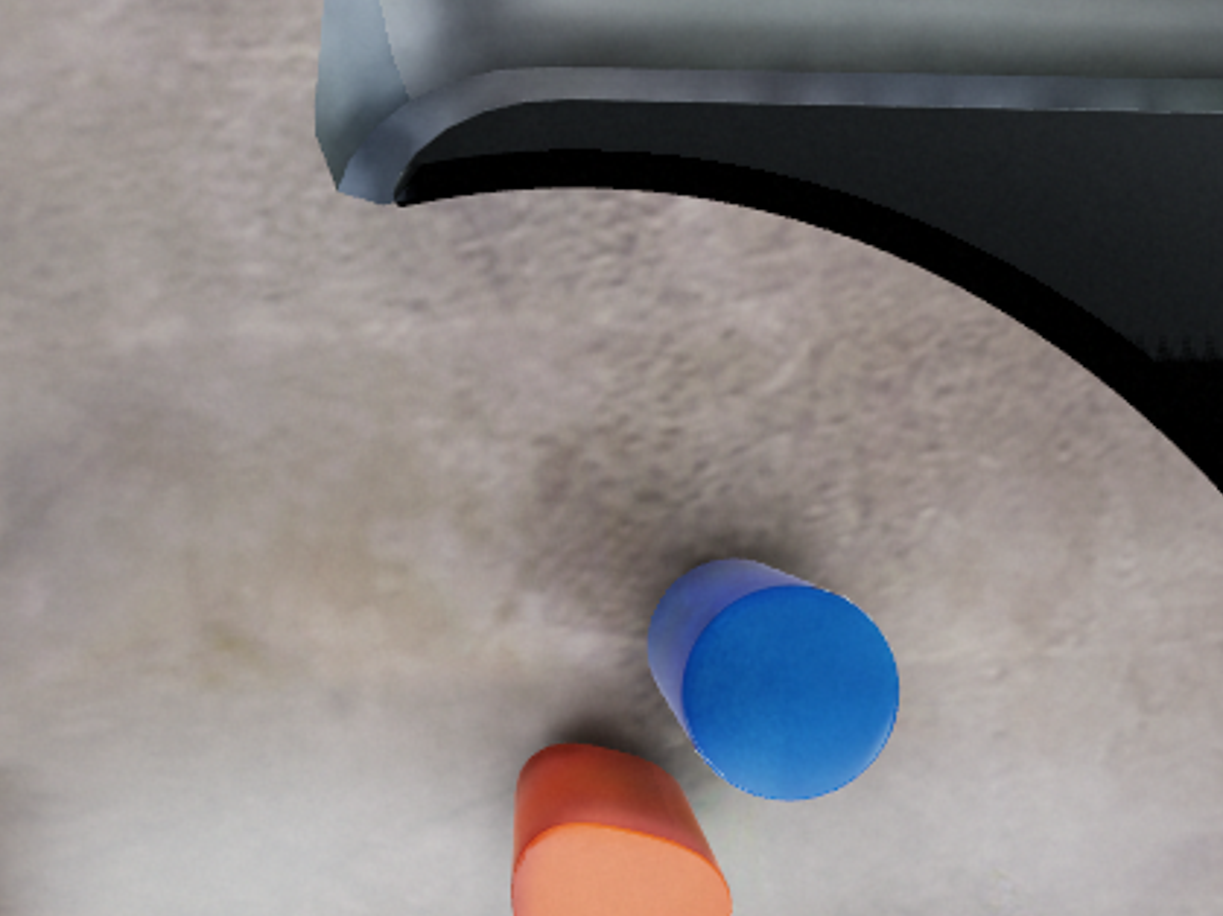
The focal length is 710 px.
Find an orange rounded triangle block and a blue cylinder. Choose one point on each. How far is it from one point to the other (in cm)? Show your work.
Orange rounded triangle block: at (593, 847), depth: about 11.8 cm
Blue cylinder: at (754, 692), depth: about 11.7 cm
Offset across the image: about 3.7 cm
Depth offset = 11.8 - 11.7 = 0.1 cm
Distance = sqrt(offset across the image^2 + depth offset^2) = sqrt(3.7^2 + 0.1^2) = 3.7 cm
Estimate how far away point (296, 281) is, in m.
0.15
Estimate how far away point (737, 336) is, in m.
0.15
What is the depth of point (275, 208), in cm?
14.5
